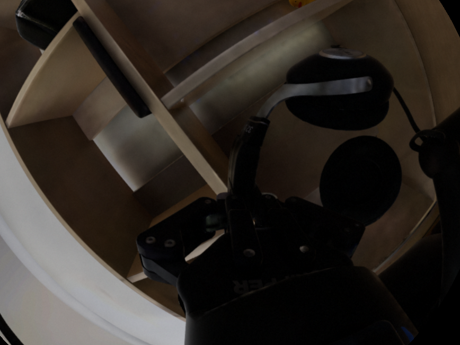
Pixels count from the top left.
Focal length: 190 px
**How would you describe where the flat dark slab near (96, 52) is, relative to the fingers, on all three gripper axes?**
left 0.167 metres; up 0.147 metres; forward 0.056 metres

